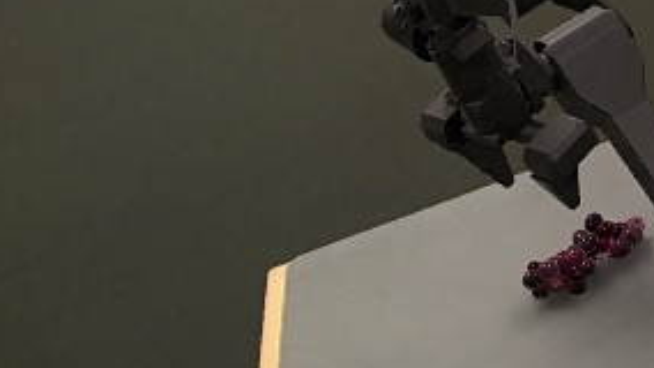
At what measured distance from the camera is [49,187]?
453.0cm

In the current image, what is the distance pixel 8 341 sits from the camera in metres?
4.622

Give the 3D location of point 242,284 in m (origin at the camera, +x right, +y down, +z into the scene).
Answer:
(-0.104, 0.124, 4.571)

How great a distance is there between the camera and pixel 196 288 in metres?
4.577

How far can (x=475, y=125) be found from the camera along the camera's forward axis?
3.332m

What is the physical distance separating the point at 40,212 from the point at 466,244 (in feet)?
3.356

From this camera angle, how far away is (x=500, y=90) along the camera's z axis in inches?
130.21

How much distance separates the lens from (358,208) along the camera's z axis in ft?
14.829

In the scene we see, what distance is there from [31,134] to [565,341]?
50.85 inches

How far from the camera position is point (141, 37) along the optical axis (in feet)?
14.571

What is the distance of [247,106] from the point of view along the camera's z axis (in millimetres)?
4472

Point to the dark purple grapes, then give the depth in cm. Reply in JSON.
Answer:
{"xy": [563, 272], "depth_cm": 344.2}

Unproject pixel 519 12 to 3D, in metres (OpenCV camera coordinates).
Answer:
(0.160, -0.143, 3.080)

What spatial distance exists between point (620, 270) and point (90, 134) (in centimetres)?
119.8
